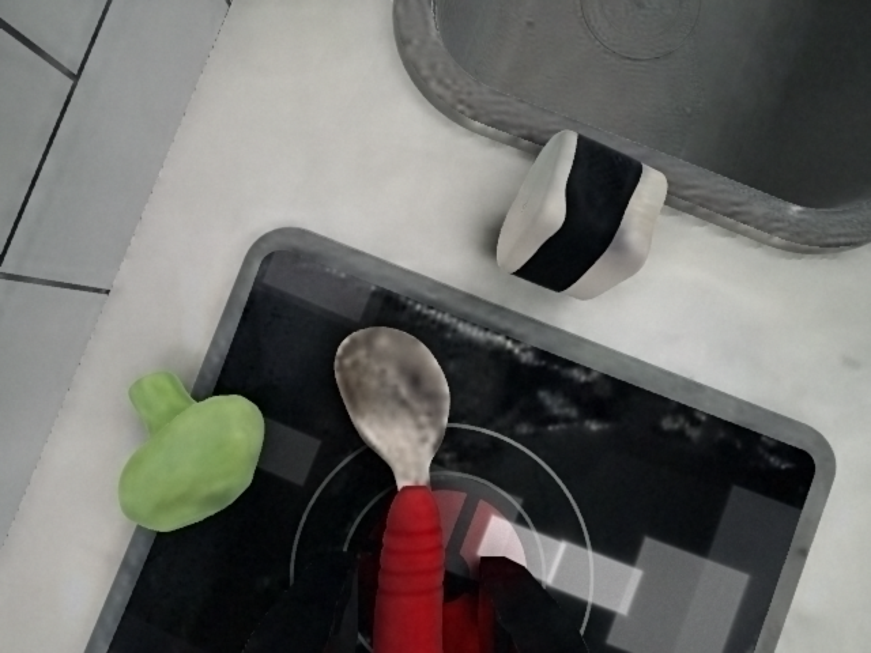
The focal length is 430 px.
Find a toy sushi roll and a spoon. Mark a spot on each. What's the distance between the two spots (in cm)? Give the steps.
Toy sushi roll: at (596, 225), depth: about 10.1 cm
Spoon: at (403, 400), depth: about 13.0 cm
Offset across the image: about 6.7 cm
Depth offset = 13.0 - 10.1 = 2.9 cm
Distance = sqrt(offset across the image^2 + depth offset^2) = sqrt(6.7^2 + 2.9^2) = 7.3 cm
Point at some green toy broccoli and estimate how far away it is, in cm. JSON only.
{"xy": [217, 437], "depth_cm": 10.5}
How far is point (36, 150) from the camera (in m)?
0.097
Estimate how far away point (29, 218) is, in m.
0.102
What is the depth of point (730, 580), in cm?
13.0
